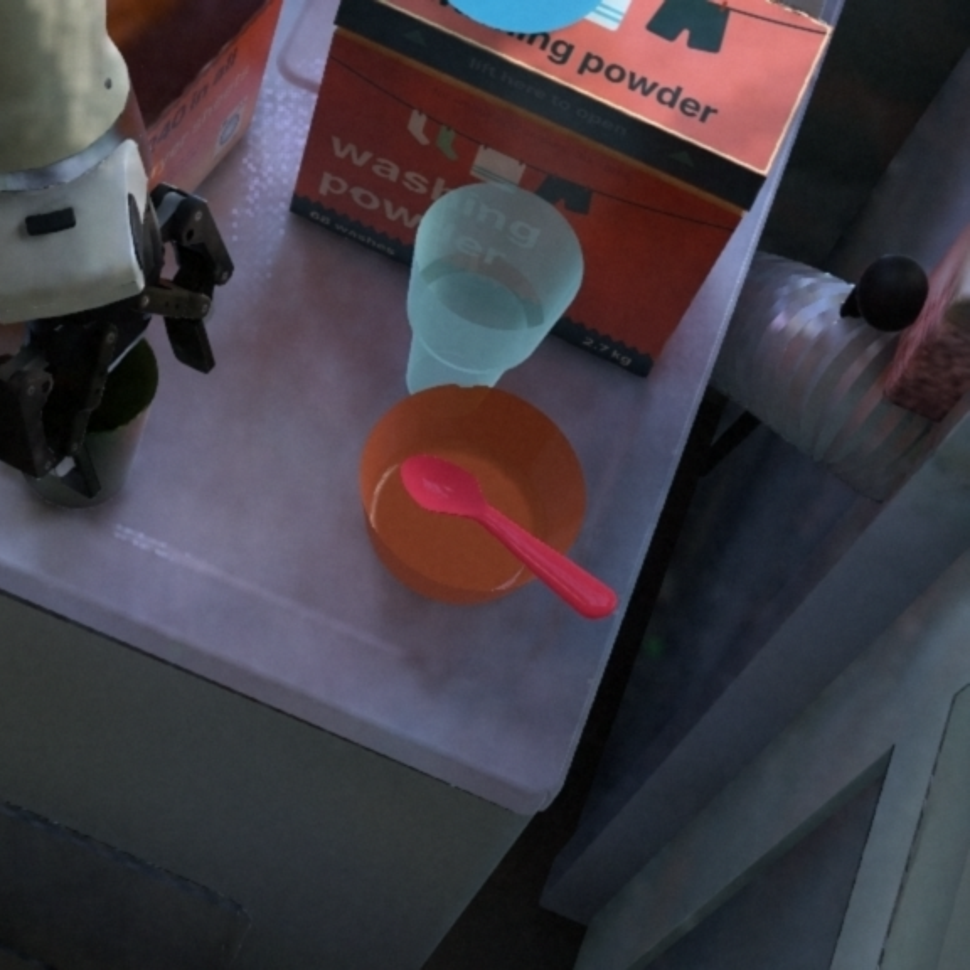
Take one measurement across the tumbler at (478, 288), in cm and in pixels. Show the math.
Actual size: about 8.6 cm
Edge pixels: (409, 287), (577, 290)
Size in the image = sqrt((577 - 409)^2 + (290 - 287)^2) = 168 px
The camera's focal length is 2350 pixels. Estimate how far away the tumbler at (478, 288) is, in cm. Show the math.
Depth = focal length * actual size / size in the image = 2350 * 8.6 / 168 = 120.3 cm
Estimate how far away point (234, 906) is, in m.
1.527
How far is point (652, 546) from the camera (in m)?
2.315
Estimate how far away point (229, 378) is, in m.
1.276
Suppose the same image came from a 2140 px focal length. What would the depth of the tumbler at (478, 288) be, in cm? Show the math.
Depth = focal length * actual size / size in the image = 2140 * 8.6 / 168 = 109.5 cm
